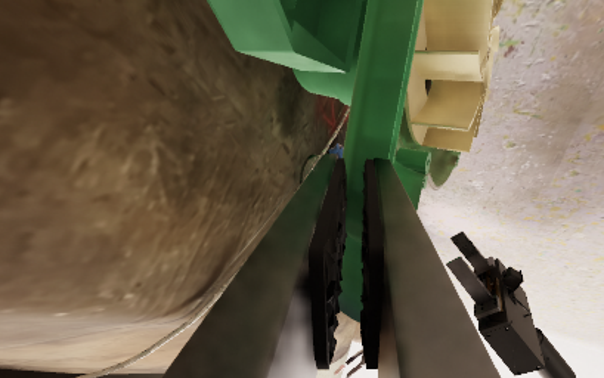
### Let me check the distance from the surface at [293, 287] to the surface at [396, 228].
0.017 meters

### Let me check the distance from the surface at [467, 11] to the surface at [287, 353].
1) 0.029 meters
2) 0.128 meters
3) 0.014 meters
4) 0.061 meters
2

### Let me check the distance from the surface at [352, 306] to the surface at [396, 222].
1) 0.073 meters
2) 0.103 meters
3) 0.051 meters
3

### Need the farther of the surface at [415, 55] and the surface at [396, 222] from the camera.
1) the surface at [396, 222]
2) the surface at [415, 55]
2

